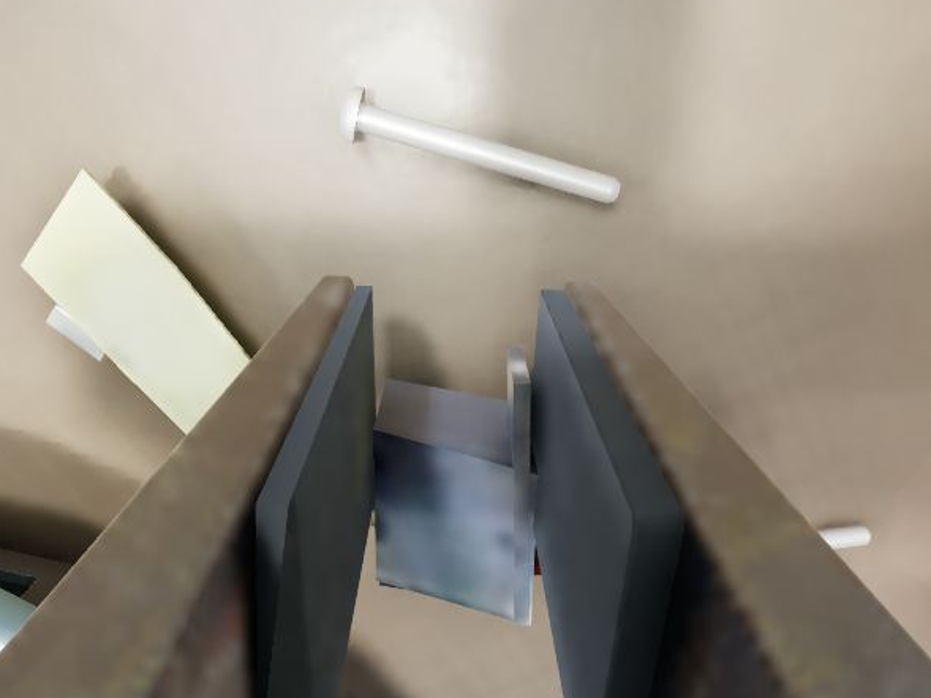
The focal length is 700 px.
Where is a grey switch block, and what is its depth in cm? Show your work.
Pixel: (440, 531)
Opposite edges: (374, 487), (537, 484)
Apparent size = sqrt((537 - 374)^2 + (487 - 484)^2) = 163 px
Real size ≈ 2.2 cm
Distance from the camera = focal length * real size / apparent size = 700 * 2.2 / 163 = 9.4 cm
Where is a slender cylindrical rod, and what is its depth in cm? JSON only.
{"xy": [512, 163], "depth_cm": 9.8}
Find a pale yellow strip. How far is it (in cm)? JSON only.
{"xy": [125, 291], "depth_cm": 10.5}
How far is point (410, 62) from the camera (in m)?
0.10
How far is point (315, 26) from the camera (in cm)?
9.6
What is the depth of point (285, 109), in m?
0.10
